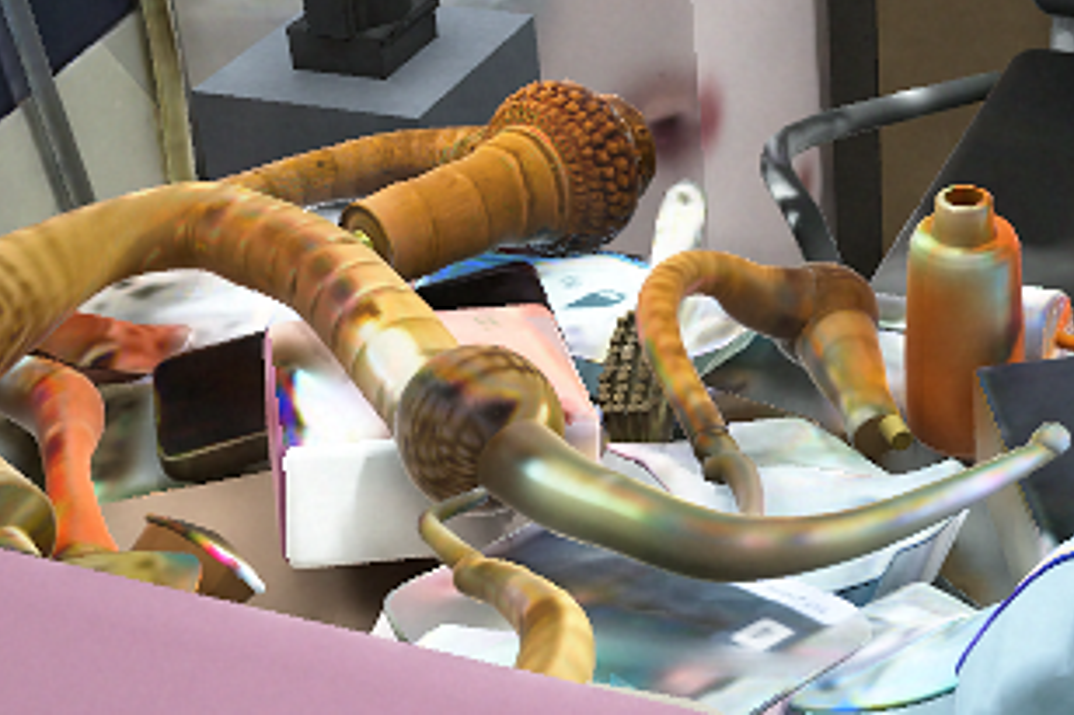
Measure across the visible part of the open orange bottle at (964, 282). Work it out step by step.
Actual span ≈ 10.3 cm
Edge pixels: (964, 184), (964, 456)
Span in the image = 456 - 184 = 272 px
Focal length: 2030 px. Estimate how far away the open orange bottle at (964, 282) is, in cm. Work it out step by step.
Depth = focal length * actual span / span in the image = 2030 * 10.3 / 272 = 76.9 cm
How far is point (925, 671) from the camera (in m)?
0.577
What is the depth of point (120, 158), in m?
1.730
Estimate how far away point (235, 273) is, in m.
0.798
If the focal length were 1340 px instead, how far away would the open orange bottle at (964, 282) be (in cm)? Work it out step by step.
Depth = focal length * actual span / span in the image = 1340 * 10.3 / 272 = 50.7 cm
